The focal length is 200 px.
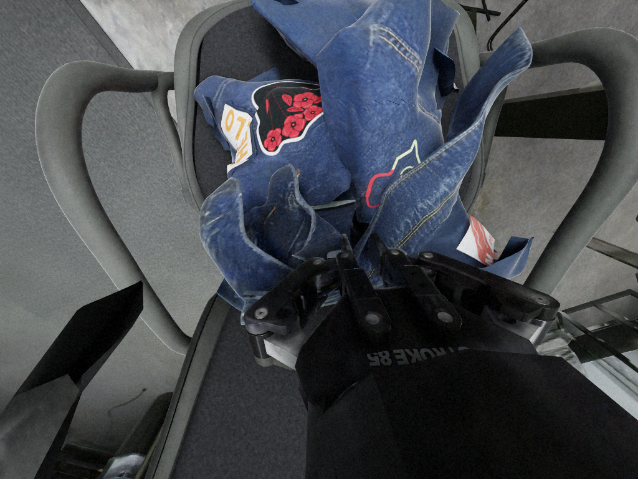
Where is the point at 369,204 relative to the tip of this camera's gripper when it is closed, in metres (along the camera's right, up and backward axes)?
(0.013, 0.035, -0.005)

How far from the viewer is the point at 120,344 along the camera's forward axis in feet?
4.37

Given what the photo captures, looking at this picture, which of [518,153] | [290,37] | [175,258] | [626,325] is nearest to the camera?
[290,37]

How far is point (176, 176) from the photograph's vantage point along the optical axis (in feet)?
2.69

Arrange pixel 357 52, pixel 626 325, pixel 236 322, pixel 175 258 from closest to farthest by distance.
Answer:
pixel 357 52 < pixel 236 322 < pixel 175 258 < pixel 626 325

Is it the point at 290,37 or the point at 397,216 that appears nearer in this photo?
the point at 397,216

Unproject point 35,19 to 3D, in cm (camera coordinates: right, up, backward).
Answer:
(-84.6, 65.6, -59.2)

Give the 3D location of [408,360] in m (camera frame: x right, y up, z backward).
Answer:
(0.029, -0.039, -0.064)

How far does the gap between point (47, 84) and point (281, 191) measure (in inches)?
9.60

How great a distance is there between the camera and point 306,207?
0.509 ft

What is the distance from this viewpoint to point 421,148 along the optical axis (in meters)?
0.19

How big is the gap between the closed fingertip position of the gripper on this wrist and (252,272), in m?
0.09

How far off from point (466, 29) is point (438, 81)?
0.14 meters

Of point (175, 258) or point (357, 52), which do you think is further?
point (175, 258)

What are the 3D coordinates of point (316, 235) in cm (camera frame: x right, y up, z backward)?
(-0.2, 0.3, -15.2)

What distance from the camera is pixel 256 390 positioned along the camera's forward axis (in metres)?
0.28

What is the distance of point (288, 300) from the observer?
0.09m

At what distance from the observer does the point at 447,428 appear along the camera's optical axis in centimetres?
3.0

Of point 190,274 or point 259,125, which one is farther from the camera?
point 190,274

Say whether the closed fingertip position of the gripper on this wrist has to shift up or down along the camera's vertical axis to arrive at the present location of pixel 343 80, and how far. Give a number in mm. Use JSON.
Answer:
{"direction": "up", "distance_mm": 149}

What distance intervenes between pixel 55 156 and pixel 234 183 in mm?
172

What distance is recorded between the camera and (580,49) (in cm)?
20.4

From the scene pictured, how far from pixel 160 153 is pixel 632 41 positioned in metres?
1.10

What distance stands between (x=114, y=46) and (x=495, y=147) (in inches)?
54.58

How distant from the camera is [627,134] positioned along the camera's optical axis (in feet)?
0.58

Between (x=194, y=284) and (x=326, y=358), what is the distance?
126.4 cm

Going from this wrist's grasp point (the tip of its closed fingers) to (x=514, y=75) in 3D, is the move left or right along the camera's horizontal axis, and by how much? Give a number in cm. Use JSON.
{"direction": "right", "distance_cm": 15.6}
